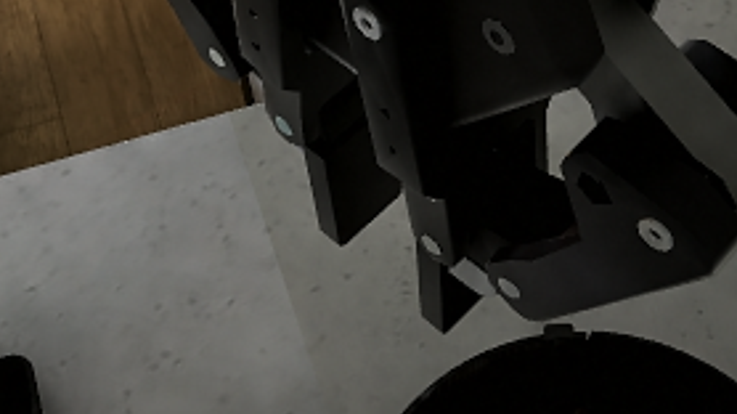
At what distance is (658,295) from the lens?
41.2 centimetres

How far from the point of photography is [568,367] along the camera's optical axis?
310 mm

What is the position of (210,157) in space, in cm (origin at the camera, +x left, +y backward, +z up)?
(6.9, -45.2, 2.2)

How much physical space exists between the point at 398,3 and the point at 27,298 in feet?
1.076

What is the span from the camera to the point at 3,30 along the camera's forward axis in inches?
65.91

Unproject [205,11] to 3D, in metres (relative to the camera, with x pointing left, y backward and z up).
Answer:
(0.030, -0.193, 0.037)

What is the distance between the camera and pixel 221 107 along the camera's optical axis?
1587mm

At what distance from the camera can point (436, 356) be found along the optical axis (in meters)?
0.402

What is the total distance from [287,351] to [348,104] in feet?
0.725

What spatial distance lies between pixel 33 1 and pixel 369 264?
4.720 ft

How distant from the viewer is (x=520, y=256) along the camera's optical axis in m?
0.161

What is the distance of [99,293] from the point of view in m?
0.421

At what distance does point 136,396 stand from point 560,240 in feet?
0.933

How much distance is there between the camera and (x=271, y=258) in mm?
426

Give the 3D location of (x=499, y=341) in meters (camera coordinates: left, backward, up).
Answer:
(-0.053, -0.404, -0.054)

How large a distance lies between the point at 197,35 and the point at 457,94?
0.075m

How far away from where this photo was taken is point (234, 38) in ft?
0.645
